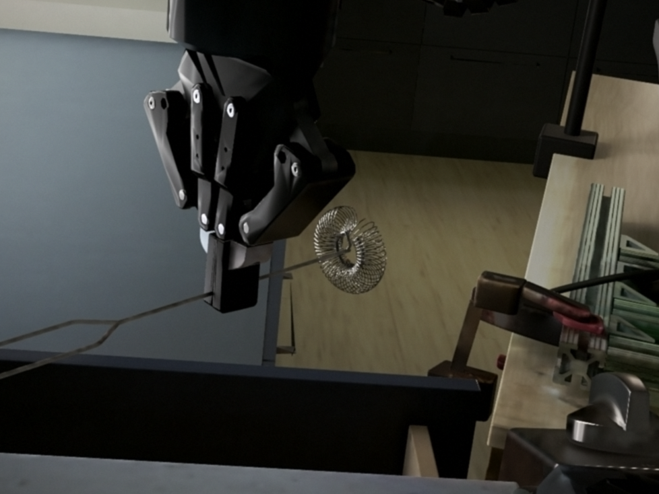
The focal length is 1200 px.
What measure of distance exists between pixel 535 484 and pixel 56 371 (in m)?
0.327

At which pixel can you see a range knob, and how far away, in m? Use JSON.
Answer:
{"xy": [615, 417], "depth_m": 0.576}

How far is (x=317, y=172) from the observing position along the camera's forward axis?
19.41 inches

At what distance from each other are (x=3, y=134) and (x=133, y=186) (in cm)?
18.5

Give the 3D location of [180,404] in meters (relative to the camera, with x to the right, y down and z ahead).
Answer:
(-0.095, 0.100, 0.765)

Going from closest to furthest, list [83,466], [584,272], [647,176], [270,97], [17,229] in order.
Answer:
1. [270,97]
2. [83,466]
3. [584,272]
4. [647,176]
5. [17,229]

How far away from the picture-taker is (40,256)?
1.681m

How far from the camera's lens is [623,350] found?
38.27 inches

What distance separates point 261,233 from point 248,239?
0.41 inches

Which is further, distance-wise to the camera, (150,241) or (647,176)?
(150,241)

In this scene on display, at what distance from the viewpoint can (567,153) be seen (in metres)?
1.582

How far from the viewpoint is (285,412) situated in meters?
0.771

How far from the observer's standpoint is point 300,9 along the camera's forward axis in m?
0.491

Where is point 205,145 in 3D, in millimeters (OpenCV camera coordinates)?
(-55, -45, 536)

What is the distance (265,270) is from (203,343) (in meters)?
0.146

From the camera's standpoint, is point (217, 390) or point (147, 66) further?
point (147, 66)

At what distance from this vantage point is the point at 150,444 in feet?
2.541

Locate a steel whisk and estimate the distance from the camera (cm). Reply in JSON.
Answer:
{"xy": [341, 235], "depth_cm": 61.0}

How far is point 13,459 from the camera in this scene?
0.554 m
